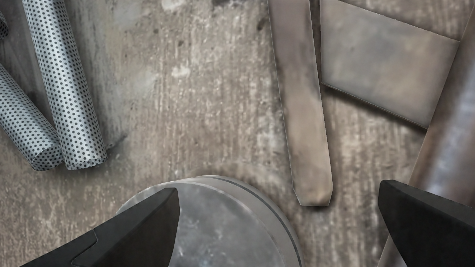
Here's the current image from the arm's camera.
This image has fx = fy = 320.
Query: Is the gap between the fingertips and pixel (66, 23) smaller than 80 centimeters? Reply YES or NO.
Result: YES.
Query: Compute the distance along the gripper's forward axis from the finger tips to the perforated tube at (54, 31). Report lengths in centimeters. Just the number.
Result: 26.3
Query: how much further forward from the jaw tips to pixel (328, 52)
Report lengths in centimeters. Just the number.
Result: 18.6
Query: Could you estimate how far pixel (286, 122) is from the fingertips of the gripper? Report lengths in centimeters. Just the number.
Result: 16.5
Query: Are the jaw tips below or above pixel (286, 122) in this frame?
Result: Below.
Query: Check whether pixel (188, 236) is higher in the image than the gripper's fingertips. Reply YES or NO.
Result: NO.
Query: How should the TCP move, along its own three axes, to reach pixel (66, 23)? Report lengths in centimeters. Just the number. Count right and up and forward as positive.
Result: [-20.8, 6.2, 28.1]
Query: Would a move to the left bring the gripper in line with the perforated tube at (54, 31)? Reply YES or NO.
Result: YES.
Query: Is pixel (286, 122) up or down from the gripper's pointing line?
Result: down
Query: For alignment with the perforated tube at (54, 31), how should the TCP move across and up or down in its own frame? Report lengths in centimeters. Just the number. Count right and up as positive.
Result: [-21.3, 5.4]
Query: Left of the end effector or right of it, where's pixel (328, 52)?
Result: right
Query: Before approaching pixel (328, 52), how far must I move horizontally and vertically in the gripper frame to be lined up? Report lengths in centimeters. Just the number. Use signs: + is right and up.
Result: [6.2, 3.7]
